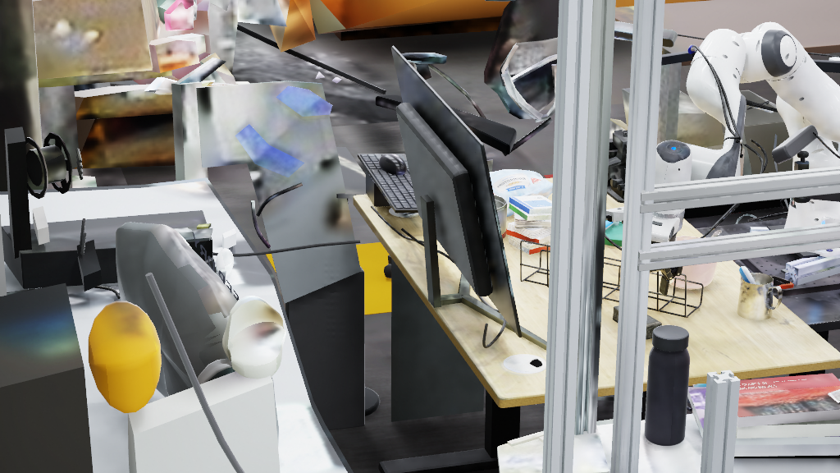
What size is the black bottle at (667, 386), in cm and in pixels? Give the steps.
Actual size ≈ 23.7 cm
Edge pixels: (664, 445), (671, 325)
Size in the image = √((671 - 664)² + (445 - 325)²) = 120 px
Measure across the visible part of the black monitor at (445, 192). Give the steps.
Actual size ≈ 61.3 cm
Edge pixels: (402, 55), (485, 316)
Size in the image = √((485 - 402)² + (316 - 55)²) = 274 px
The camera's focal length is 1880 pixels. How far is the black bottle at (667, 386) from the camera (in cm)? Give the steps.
Distance from the camera = focal length · actual size / size in the image = 1880 · 23.7 / 120 = 371.3 cm
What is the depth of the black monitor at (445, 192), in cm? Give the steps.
Distance from the camera = focal length · actual size / size in the image = 1880 · 61.3 / 274 = 420.6 cm
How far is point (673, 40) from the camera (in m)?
4.55
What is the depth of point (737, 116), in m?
3.95
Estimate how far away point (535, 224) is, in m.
4.45
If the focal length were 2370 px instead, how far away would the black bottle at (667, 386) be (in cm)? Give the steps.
Distance from the camera = focal length · actual size / size in the image = 2370 · 23.7 / 120 = 468.1 cm
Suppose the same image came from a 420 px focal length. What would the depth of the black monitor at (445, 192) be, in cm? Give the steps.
Distance from the camera = focal length · actual size / size in the image = 420 · 61.3 / 274 = 94.0 cm
